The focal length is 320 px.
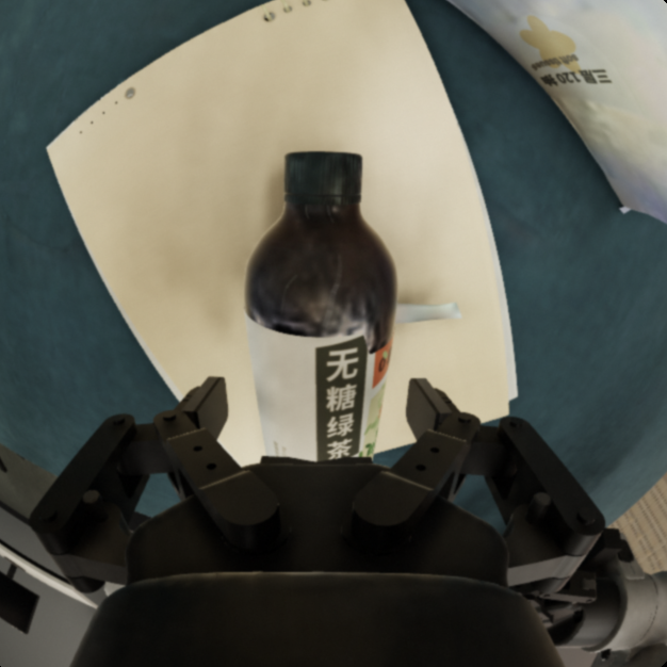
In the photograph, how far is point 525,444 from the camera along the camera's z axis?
84 mm

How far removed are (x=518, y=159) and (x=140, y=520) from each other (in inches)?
23.17

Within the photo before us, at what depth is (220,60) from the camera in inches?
4.27

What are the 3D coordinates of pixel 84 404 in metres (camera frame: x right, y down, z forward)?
(-0.216, 0.062, 0.219)

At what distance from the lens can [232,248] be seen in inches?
6.21

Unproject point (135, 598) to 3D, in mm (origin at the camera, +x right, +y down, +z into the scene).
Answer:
(-21, 28, 22)

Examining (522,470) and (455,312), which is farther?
(455,312)

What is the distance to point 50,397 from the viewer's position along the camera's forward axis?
0.708ft

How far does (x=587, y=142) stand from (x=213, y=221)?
0.219 meters

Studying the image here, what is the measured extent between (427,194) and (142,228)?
15.1 cm

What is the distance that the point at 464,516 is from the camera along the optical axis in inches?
2.40

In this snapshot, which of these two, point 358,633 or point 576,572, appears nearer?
point 358,633

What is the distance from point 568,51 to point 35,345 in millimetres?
388

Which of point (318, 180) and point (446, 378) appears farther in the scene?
point (446, 378)

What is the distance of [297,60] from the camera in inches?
4.40

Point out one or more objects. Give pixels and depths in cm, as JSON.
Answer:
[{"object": "dark brown bottle", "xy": [301, 340], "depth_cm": 11.1}]

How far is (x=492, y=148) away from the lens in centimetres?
13.9

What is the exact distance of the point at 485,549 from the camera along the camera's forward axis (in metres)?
0.051
